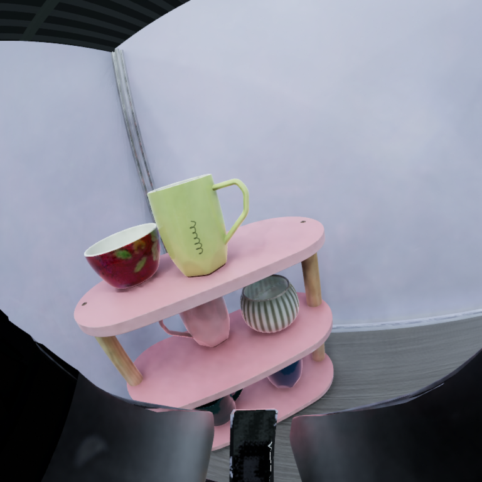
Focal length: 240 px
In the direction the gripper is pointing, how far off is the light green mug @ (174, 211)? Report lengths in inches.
7.4
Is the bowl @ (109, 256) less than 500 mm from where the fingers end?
yes
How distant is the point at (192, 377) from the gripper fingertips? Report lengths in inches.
13.0
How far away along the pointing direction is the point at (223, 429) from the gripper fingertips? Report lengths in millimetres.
310
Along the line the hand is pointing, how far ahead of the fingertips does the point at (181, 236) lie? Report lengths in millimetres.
197
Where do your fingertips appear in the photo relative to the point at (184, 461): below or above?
above
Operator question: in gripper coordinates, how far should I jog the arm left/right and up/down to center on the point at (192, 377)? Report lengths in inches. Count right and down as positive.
[-3.2, 6.5]
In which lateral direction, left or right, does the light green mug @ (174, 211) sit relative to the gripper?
left
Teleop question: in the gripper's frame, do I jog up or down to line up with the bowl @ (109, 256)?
up
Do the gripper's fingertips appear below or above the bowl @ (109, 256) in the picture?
below
